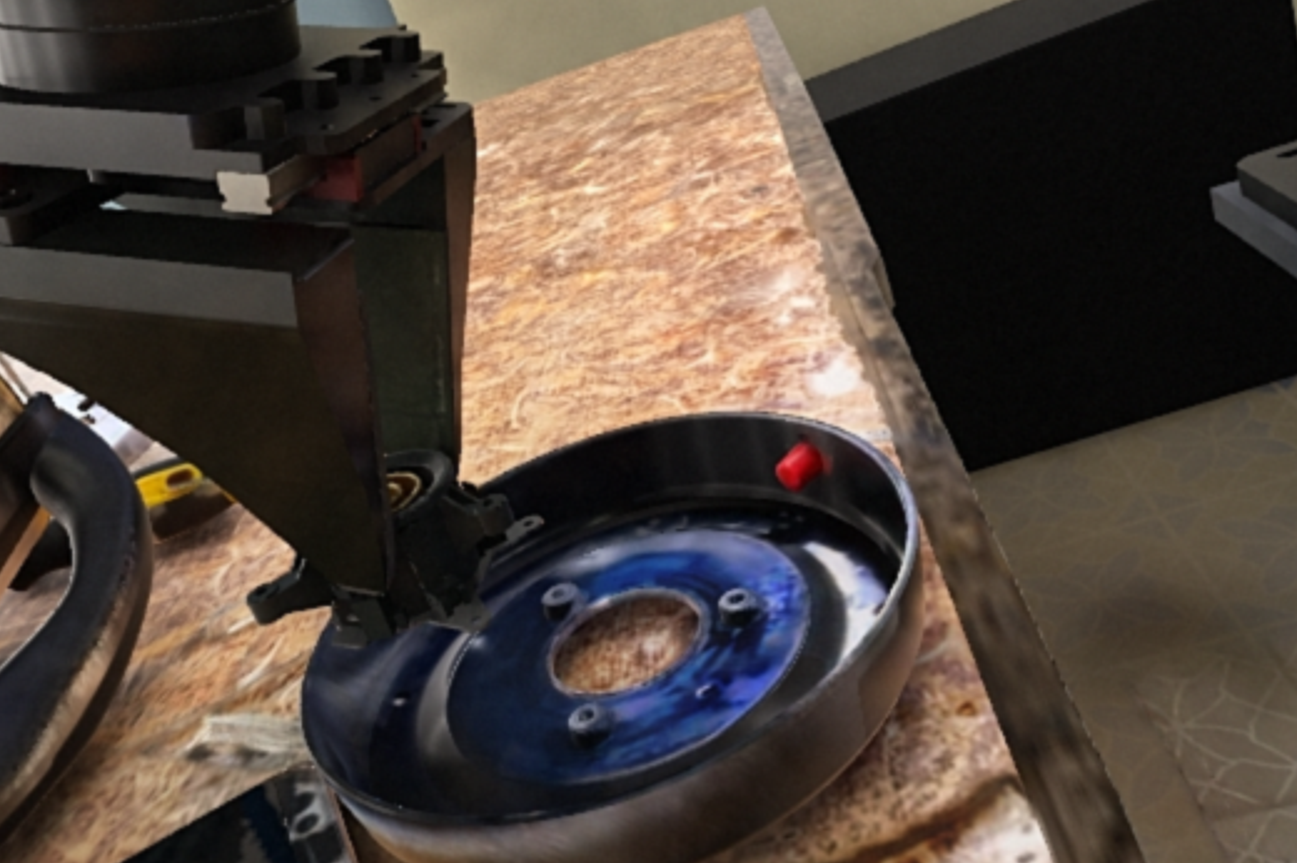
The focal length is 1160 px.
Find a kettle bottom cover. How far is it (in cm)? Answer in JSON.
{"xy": [809, 525], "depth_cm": 31.5}
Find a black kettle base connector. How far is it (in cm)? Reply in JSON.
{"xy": [462, 547], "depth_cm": 25.2}
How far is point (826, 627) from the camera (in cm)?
26.8
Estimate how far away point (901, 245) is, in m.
1.90
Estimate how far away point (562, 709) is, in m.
0.27
